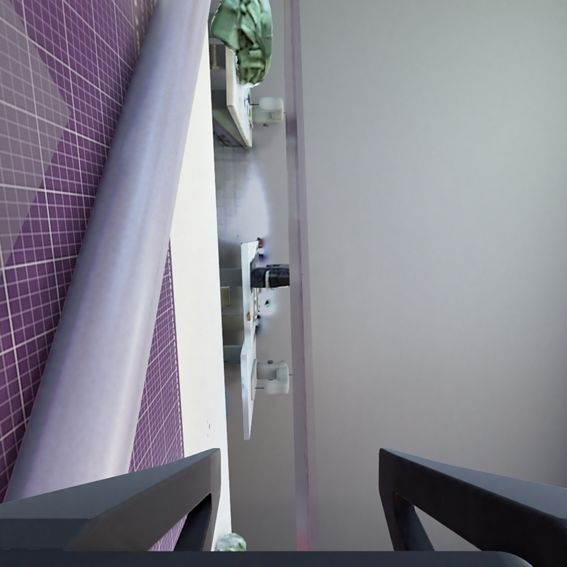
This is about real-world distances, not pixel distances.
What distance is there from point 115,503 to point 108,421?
0.677 ft

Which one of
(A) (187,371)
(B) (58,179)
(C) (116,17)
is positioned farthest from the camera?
(A) (187,371)

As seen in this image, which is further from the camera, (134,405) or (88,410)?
(134,405)

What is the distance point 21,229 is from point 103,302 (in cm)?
6.8

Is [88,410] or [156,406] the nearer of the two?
[88,410]

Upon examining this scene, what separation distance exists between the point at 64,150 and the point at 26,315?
5.25 inches

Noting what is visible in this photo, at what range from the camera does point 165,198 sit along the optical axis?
0.33 m

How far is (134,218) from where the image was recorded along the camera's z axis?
0.30 metres

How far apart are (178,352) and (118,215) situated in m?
0.35

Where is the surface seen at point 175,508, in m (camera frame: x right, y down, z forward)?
(-0.021, 0.044, 0.072)

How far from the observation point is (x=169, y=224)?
0.34 m

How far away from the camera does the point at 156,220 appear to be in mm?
313

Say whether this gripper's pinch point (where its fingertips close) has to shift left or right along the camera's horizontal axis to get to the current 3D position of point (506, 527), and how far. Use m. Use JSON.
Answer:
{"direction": "right", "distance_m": 0.028}

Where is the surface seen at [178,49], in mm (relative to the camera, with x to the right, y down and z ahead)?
(-123, -273, 424)

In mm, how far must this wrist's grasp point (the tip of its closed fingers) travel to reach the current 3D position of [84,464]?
162

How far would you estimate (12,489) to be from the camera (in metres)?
0.21

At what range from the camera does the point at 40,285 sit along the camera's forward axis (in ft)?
0.84

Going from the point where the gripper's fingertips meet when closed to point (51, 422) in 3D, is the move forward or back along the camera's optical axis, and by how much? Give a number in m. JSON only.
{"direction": "forward", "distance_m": 0.103}

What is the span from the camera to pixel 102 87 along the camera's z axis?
13.73 inches

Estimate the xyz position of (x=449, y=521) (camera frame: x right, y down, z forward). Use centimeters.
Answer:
(3.2, 4.6, 7.0)

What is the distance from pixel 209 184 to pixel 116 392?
71.3cm

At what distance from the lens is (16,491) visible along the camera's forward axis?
203mm

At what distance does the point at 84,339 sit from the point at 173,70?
12.53 inches

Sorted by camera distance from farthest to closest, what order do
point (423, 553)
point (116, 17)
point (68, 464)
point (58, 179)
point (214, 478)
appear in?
1. point (116, 17)
2. point (58, 179)
3. point (68, 464)
4. point (214, 478)
5. point (423, 553)

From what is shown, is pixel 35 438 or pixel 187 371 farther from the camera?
pixel 187 371

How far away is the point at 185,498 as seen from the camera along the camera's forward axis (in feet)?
0.26

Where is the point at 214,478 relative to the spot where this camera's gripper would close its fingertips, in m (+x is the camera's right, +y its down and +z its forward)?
(-0.025, -0.004, -0.012)
